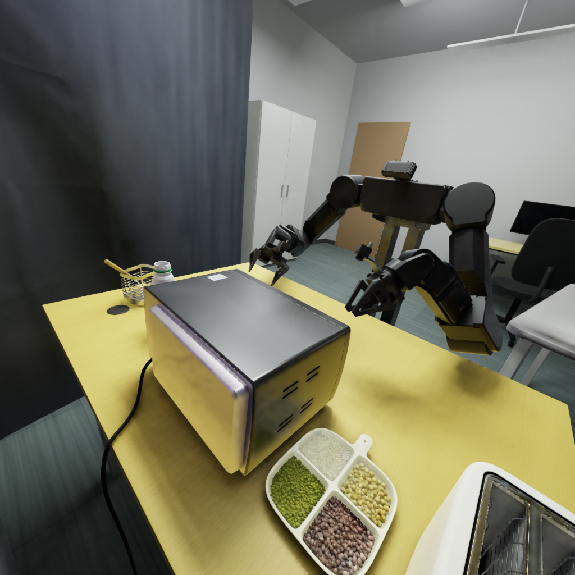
When the white compartment tray located at 331,486 and the surface at 39,552 are compared by distance to the camera, the closer is the white compartment tray located at 331,486.
Of the pair the surface at 6,247 and the black toaster oven located at 288,366, the one farther out is the surface at 6,247.
As far as I can tell, the surface at 128,80 is 109.9 cm from the camera.
